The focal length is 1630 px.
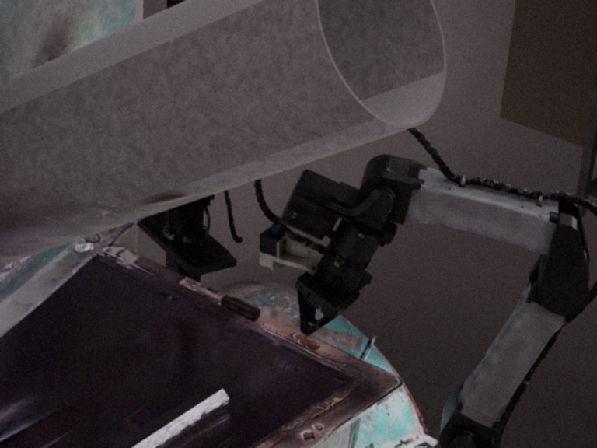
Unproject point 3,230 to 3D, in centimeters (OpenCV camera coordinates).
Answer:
(-36.7, 0.8, 202.7)

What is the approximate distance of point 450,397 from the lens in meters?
2.172

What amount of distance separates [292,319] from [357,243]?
0.615 ft

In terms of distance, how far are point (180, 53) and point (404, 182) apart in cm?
35.2

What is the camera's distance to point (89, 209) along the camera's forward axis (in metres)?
1.944

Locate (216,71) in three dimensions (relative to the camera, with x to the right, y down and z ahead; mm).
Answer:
(-87, -162, 1737)

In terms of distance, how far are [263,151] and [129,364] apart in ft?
2.361

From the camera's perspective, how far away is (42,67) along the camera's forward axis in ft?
6.514

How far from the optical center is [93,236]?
2399mm

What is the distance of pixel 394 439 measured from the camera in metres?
2.352

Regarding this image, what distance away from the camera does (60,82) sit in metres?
1.913

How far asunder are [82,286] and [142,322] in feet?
0.401

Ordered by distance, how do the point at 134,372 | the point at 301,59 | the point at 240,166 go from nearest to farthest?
the point at 301,59 < the point at 240,166 < the point at 134,372

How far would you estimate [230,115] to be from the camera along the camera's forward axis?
174.7 centimetres

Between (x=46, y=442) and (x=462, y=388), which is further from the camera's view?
(x=46, y=442)

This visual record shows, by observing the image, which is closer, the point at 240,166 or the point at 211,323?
the point at 240,166

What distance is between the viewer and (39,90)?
1937 mm
